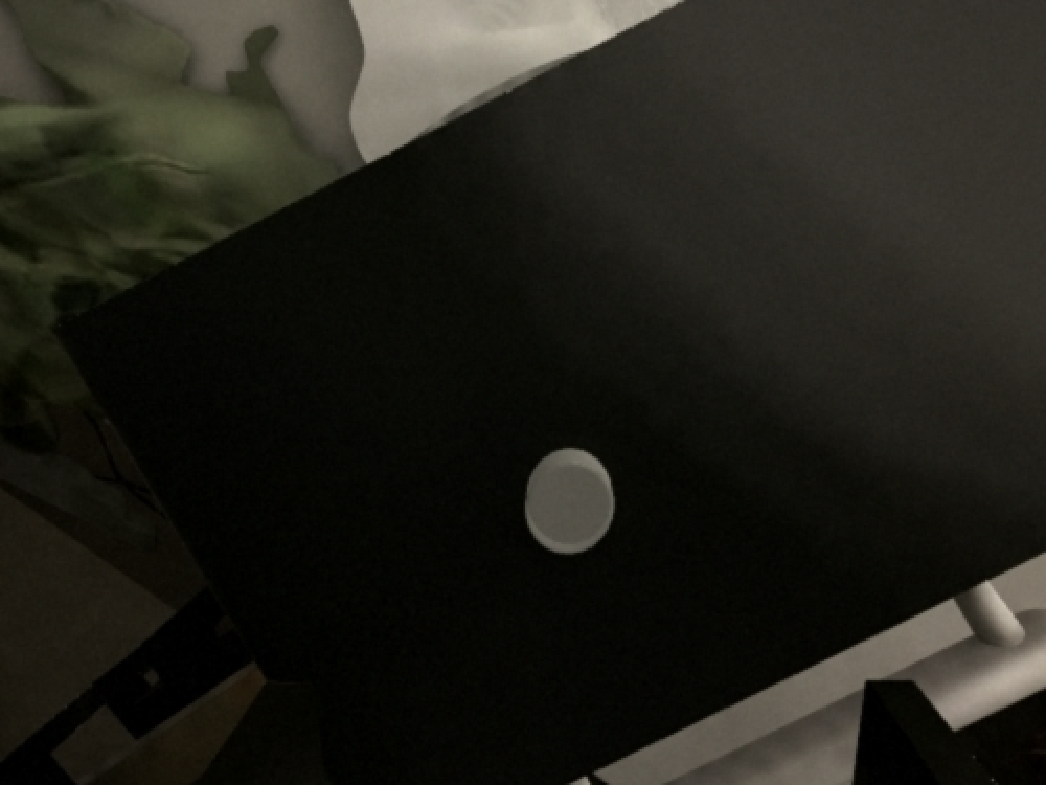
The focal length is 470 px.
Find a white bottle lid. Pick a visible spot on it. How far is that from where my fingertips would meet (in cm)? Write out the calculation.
Where the fingertips would meet: pixel (589, 665), depth ≈ 8.6 cm
White bottle lid: pixel (584, 486), depth ≈ 13.4 cm
Ahead = object depth - fingertip depth = 13.4 - 8.6 = 4.8 cm
Right of the fingertips ≈ 0.1 cm
Down from the fingertips ≈ -1.7 cm
Total distance = √(ahead² + right² + down²) = √(4.8² + 0.1² + (-1.7)²) = 5.1 cm
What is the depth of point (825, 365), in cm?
14.0
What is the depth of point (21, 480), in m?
0.362
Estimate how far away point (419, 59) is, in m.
0.290
